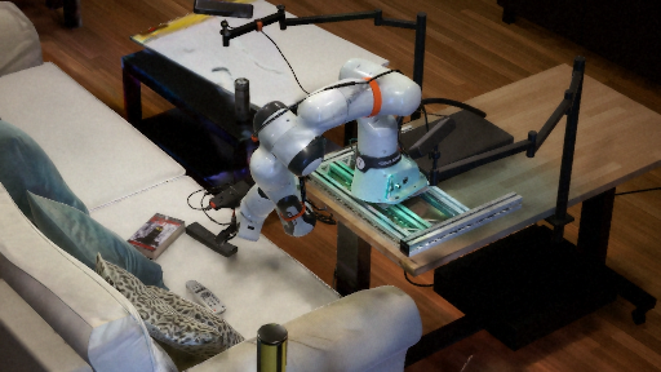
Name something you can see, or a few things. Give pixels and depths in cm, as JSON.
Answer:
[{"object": "black handset", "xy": [233, 249], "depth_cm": 439.2}, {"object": "silver remote control", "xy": [213, 302], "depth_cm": 420.2}, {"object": "paperback book", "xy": [156, 225], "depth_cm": 448.7}, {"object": "post", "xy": [266, 350], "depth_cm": 322.7}]

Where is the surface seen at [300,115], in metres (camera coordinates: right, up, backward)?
(-0.079, 0.182, -3.811)

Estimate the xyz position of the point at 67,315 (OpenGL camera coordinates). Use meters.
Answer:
(-0.638, -0.315, -3.569)

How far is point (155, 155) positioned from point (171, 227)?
501 mm

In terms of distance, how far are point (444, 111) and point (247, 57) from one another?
1190 millimetres

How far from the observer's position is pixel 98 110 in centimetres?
514.2

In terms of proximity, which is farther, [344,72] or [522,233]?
[522,233]

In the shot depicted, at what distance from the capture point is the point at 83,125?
5.03m

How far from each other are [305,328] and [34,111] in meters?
1.72

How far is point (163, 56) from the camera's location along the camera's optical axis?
18.473ft

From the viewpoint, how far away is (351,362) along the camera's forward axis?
3843 millimetres

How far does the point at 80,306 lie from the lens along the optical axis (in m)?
3.56

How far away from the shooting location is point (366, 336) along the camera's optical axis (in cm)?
387.3

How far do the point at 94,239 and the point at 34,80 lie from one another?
1381 millimetres

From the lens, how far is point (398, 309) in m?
3.95

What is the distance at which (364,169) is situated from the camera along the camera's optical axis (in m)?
4.09

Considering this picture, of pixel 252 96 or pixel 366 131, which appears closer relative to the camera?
pixel 366 131

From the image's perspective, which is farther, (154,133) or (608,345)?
(154,133)
